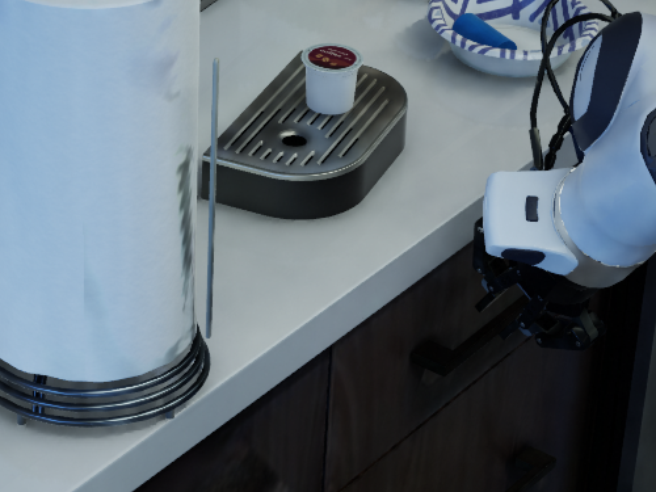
Which is the closer of the two, the drip tray at (264, 198) or the paper towel roll at (92, 104)?
(a) the drip tray
(b) the paper towel roll
(b) the paper towel roll
For this image, determine the depth of the small pod at (322, 91).
(a) 7ft
(b) 3ft
(c) 5ft
(a) 7ft
Say the depth of the spot at (290, 173).
(a) 4ft
(b) 2ft
(c) 1ft
(d) 7ft
(d) 7ft
Estimate how far from the lens the paper towel holder at (200, 348) is.
(a) 3ft
(b) 6ft
(b) 6ft
quick q: the spot at (365, 155) under 10ft from the cam?
(a) Yes
(b) No
(a) Yes
Give the depth of the spot at (343, 0) relative to the camera.
(a) 8ft
(b) 14ft
(c) 26ft
(a) 8ft
